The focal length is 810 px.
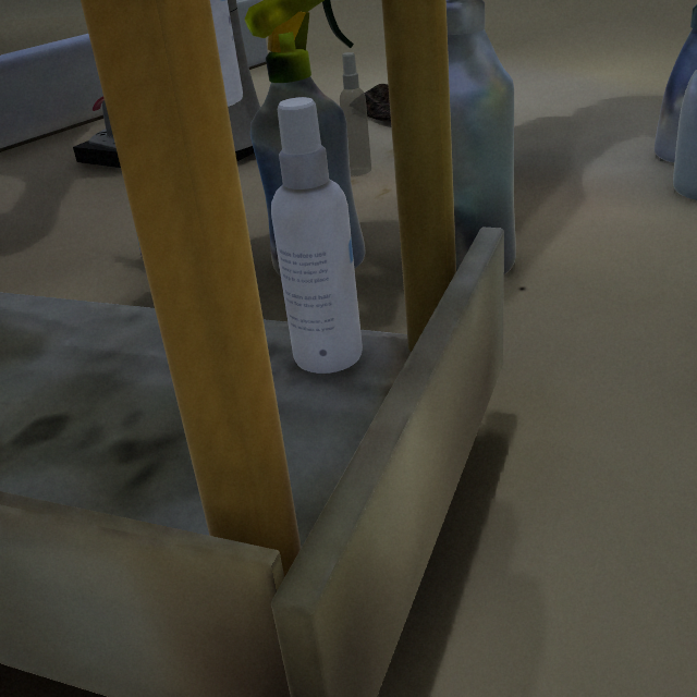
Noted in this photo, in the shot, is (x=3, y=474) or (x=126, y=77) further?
(x=3, y=474)

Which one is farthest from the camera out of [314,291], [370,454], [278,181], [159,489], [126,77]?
[278,181]

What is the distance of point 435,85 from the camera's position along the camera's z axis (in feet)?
1.15

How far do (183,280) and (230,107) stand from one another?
747 millimetres

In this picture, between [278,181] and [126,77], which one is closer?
[126,77]

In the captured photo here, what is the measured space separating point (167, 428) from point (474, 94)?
1.008 feet

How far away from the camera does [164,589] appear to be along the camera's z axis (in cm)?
23.3

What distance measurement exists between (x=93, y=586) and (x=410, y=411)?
11.5 cm

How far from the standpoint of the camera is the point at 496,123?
0.55 m

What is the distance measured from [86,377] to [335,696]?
26.2cm

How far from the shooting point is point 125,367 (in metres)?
0.44

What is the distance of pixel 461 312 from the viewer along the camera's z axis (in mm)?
330

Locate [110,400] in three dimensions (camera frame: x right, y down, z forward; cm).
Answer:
(-12.2, 2.7, 41.5)

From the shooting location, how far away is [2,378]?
445mm

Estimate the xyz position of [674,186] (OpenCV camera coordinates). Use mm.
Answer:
(292, -145, 725)

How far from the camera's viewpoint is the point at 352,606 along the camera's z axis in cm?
23.6

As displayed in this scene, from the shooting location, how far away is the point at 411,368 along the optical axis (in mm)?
296

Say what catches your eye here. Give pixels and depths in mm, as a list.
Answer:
- small white spray bottle (338, 343): 407 mm
